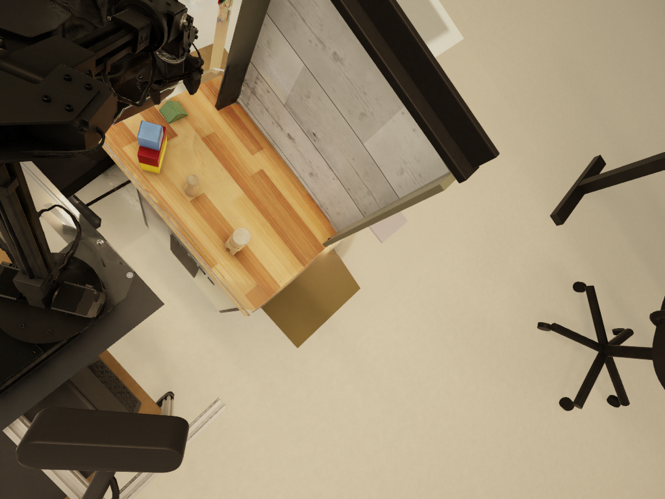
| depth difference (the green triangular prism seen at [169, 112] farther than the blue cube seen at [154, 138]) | 92 millimetres |
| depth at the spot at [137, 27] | 334 millimetres |
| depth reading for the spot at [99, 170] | 1029 millimetres |
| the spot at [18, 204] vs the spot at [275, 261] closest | The spot at [18, 204] |
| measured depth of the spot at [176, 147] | 631 millimetres |
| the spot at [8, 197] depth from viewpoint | 250 millimetres |
